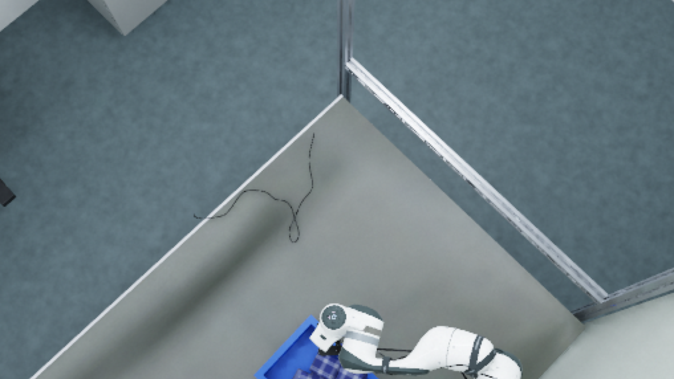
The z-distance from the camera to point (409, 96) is 3.8 m.
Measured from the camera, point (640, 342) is 2.0 m away.
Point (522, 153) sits 3.7 m from the camera.
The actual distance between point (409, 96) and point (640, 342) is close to 2.0 m.
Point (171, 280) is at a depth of 2.8 m.
